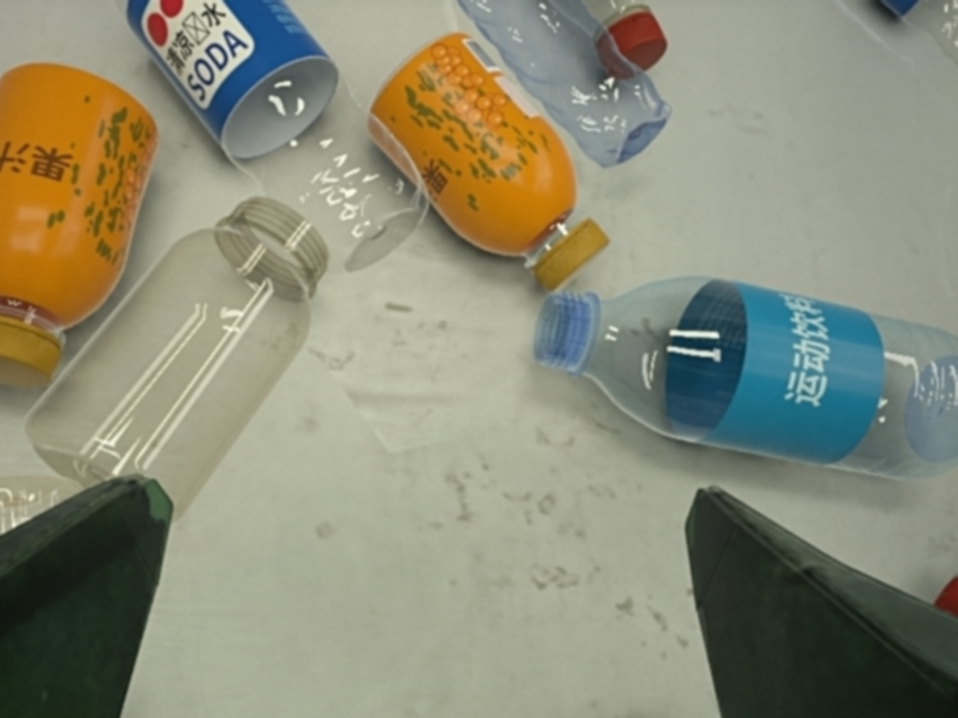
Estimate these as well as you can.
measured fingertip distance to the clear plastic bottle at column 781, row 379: 28.6 cm
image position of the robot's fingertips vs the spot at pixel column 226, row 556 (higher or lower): higher
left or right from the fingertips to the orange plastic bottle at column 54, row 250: left
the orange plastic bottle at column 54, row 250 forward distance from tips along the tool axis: 17.3 cm
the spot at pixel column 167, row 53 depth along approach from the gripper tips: 28.5 cm
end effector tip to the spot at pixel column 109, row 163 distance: 27.0 cm
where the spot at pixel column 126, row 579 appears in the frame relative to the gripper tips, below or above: below
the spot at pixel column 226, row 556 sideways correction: 8.5 cm left
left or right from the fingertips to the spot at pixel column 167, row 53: left
